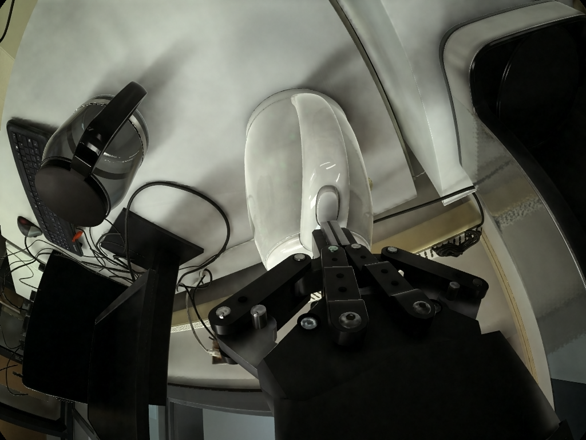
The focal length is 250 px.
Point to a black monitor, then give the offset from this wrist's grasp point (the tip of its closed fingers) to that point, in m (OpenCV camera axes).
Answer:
(143, 351), offset (-0.218, 0.160, 0.078)

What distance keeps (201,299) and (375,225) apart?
63.8 centimetres

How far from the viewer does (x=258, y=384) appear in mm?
532

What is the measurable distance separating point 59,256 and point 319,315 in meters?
0.971

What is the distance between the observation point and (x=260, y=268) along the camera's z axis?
731 mm

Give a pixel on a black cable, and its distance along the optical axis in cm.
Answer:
(138, 189), 42.3 cm

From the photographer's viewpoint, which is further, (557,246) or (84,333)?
(84,333)

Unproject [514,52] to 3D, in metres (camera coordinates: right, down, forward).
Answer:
(0.177, -0.133, 0.109)

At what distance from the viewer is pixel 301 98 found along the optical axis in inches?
8.07

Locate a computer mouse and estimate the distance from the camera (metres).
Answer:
[29,228], 0.451 metres

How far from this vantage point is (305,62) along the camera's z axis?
0.932 feet

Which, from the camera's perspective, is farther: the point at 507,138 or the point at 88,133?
the point at 88,133

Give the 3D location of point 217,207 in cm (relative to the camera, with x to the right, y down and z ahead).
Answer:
(-15.4, -2.5, 48.8)

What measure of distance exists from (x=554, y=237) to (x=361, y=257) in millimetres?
136

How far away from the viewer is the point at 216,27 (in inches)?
9.17

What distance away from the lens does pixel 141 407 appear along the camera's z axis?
0.204m

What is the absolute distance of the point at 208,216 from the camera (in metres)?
0.519

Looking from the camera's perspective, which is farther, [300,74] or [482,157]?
[300,74]

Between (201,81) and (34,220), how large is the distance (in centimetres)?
70.4

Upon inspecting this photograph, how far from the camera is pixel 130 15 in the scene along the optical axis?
191 millimetres
